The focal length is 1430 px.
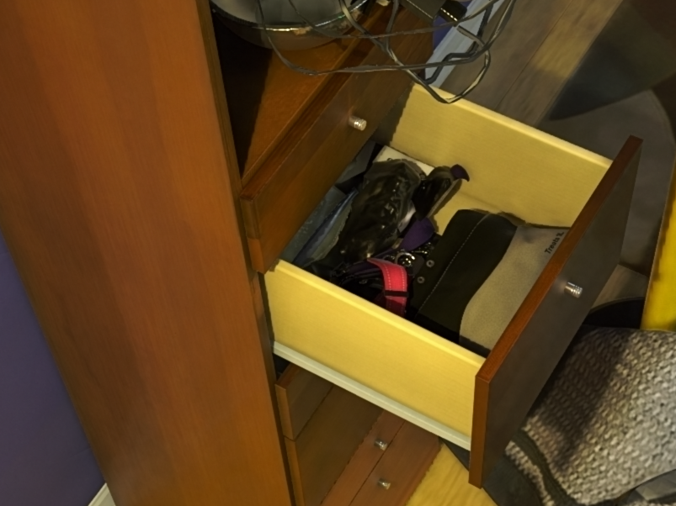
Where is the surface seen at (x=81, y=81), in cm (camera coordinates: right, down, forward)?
(-24.1, -16.2, 134.2)

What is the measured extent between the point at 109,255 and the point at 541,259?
0.482m

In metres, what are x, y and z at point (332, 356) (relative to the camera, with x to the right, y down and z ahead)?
(-0.006, 0.114, 1.562)

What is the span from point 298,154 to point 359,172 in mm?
301

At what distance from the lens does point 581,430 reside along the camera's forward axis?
228.7 centimetres

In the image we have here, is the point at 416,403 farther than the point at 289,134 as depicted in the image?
Yes

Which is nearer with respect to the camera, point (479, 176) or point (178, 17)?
point (178, 17)

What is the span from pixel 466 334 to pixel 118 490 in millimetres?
938

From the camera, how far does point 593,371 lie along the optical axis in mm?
2314

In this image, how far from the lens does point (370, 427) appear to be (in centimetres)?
199.9

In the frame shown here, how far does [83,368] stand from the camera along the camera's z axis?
1927mm

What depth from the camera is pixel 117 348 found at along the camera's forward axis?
180.3cm

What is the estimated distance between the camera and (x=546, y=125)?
280.3cm

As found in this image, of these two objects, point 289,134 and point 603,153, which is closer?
point 289,134

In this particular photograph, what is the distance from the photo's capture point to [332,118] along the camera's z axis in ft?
4.716

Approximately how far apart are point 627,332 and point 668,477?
26.3 centimetres

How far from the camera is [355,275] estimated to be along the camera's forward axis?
5.286 ft
